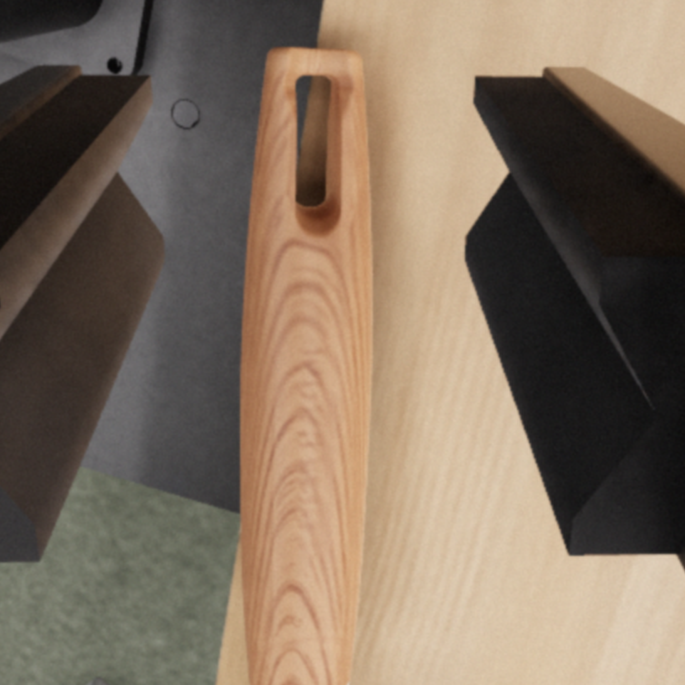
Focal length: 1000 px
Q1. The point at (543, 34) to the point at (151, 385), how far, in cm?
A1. 35.1 cm

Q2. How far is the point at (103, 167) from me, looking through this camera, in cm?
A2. 8.4 cm

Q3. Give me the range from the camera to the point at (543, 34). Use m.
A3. 0.164 m

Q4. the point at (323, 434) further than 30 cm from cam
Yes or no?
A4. no

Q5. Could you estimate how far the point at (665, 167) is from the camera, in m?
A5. 0.071 m

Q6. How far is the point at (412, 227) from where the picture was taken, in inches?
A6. 7.1 in

